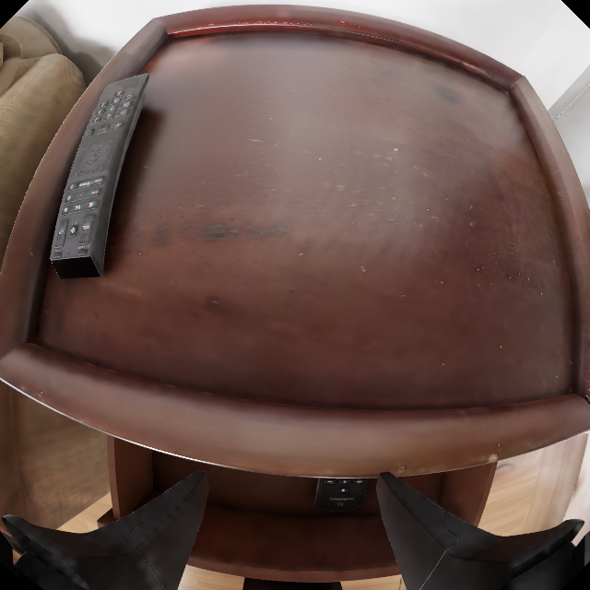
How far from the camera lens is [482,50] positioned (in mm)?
248

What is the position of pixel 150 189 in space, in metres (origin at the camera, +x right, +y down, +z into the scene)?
(-0.100, -0.073, 0.162)

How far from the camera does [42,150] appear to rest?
242 mm

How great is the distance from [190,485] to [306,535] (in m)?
0.207

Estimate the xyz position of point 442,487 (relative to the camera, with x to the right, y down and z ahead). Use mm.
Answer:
(175, 227, 234)

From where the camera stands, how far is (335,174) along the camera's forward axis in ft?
0.548

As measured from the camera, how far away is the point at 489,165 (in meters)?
0.178

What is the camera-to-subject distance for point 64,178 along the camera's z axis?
150mm

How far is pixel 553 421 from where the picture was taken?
4.61 inches

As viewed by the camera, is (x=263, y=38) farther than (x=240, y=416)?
Yes

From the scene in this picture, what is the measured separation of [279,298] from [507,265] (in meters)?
0.168

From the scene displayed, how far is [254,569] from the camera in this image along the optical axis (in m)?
0.138

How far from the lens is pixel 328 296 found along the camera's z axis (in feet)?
0.496

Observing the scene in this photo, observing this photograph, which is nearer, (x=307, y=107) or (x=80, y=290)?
(x=80, y=290)

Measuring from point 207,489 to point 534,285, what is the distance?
0.251 m

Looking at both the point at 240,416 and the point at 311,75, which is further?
the point at 311,75

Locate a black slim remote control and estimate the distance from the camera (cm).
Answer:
(97, 196), 14.0 cm

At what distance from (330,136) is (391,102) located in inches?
3.10
